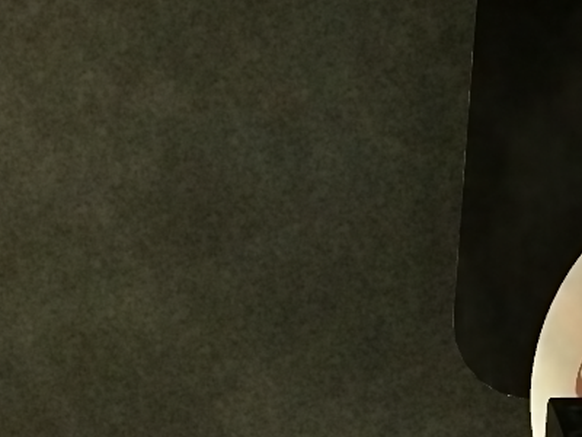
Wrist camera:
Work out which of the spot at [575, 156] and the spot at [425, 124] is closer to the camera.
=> spot at [575, 156]
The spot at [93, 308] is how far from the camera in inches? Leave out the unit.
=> 43.5
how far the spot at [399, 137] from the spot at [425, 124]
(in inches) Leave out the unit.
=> 1.0
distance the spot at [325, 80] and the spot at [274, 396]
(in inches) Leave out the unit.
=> 11.7
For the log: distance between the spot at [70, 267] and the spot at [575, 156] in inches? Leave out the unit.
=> 34.0
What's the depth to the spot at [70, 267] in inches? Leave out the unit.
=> 43.5
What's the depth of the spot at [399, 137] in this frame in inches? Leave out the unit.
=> 41.6
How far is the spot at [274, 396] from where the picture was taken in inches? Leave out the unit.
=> 42.6
